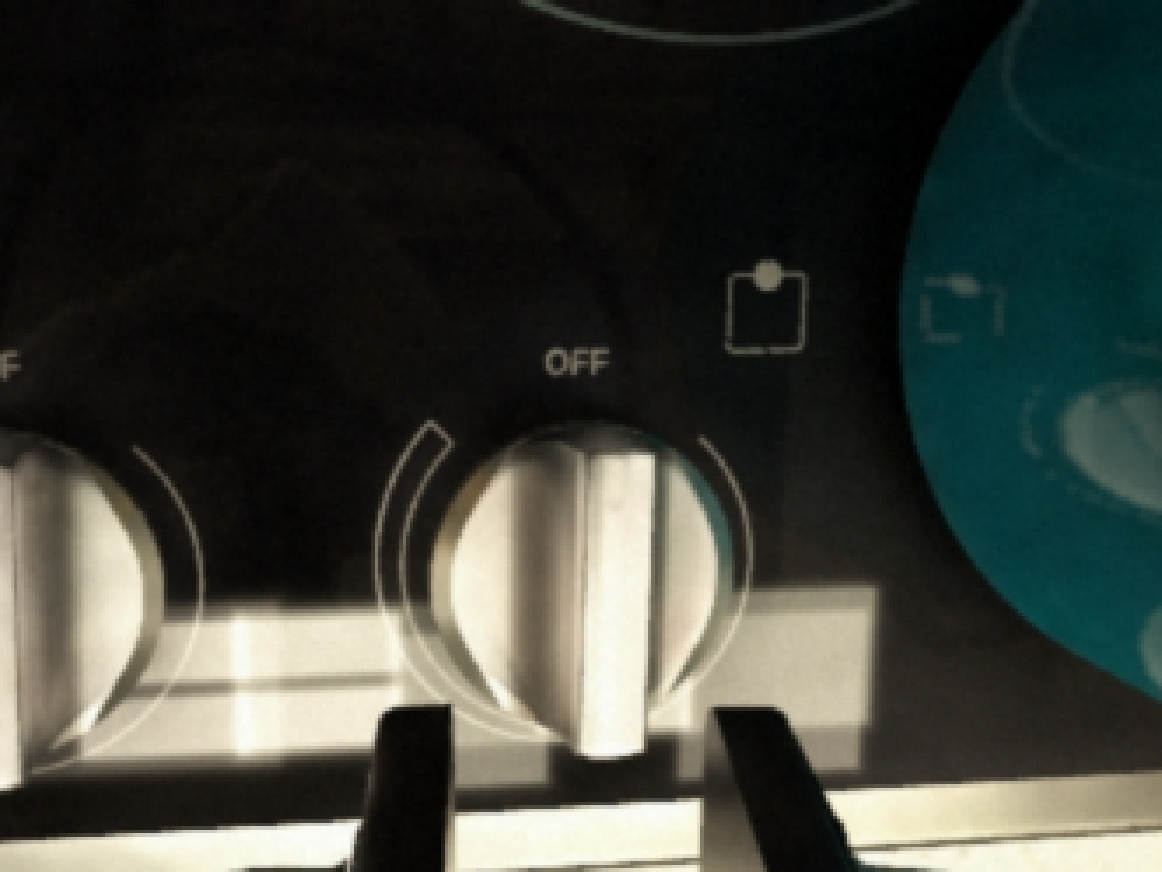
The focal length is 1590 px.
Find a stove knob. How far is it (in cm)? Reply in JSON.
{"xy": [624, 558], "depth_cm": 19.5}
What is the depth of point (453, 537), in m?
0.206
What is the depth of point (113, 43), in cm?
19.0
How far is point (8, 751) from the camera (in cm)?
18.5
